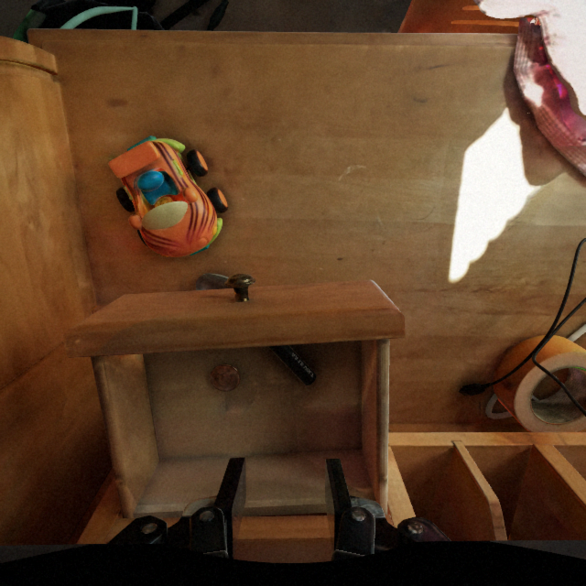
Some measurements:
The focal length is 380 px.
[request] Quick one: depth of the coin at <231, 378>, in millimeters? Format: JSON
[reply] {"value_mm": 304}
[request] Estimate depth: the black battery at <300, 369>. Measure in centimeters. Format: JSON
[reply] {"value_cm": 28.9}
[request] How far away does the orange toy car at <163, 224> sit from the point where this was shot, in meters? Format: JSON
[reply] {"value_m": 0.371}
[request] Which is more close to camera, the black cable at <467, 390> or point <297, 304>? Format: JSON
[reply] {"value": "point <297, 304>"}
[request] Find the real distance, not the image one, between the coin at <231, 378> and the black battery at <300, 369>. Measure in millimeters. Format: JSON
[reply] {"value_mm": 59}
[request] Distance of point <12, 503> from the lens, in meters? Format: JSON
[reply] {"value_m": 0.318}
